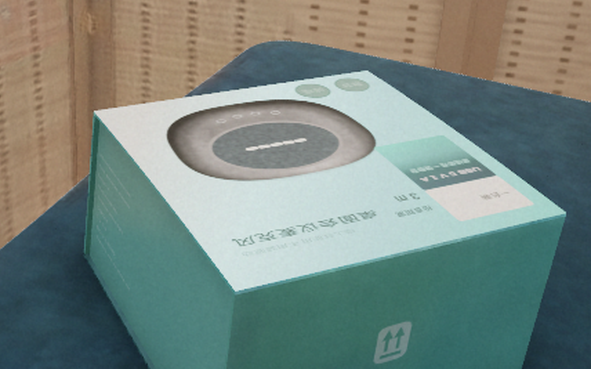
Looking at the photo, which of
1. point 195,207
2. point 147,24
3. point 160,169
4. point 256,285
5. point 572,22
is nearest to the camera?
point 256,285

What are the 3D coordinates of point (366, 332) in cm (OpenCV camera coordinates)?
(2.9, 6.1, 38.0)

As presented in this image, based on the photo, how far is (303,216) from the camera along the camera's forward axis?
0.38 meters

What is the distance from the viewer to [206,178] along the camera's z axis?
39.8 cm

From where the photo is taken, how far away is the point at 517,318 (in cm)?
42.8

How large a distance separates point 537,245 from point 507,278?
2.0 centimetres

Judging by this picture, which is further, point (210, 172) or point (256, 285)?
point (210, 172)

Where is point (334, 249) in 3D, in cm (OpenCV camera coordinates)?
(1.5, 2.6, 36.1)

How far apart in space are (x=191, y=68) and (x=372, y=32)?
0.806 feet

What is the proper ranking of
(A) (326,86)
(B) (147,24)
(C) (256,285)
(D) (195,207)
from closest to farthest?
(C) (256,285), (D) (195,207), (A) (326,86), (B) (147,24)

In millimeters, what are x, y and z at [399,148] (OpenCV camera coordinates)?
(50, -17, 441)

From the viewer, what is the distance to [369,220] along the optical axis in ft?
1.25

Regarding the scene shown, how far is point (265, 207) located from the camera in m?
0.38

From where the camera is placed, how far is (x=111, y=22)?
3.884ft

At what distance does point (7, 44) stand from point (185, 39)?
23.0cm

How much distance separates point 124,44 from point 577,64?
580mm

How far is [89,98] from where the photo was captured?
1.24 m

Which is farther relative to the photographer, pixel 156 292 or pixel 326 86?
pixel 326 86

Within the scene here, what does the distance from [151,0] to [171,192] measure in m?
0.83

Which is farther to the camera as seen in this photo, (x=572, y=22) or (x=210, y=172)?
(x=572, y=22)

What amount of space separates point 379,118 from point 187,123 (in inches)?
3.90

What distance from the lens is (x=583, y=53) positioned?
112.4 centimetres

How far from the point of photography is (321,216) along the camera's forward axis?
1.249 feet
